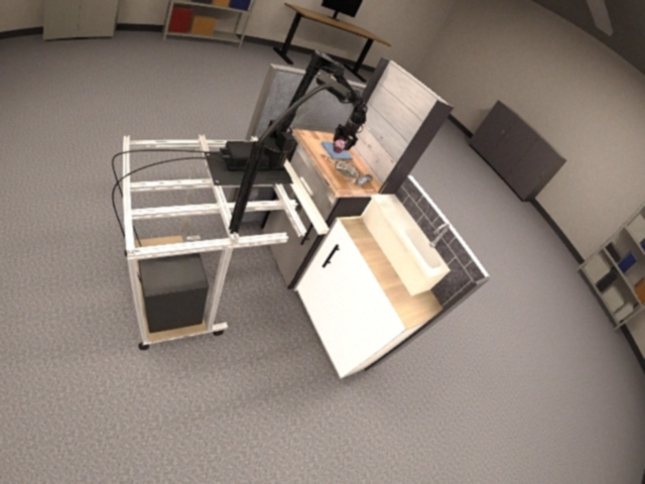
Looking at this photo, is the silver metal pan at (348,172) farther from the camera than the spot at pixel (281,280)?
no
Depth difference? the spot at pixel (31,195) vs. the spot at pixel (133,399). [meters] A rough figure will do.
Close to 0.3 m.
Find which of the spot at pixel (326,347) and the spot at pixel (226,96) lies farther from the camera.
The spot at pixel (226,96) is farther.
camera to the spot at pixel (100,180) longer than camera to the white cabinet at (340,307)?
yes
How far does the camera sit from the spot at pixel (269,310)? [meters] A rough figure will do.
I'd estimate 1.4 m.
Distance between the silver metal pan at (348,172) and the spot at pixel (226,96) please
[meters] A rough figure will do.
1.9 m or so.
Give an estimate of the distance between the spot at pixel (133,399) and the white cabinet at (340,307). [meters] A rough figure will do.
roughly 0.8 m
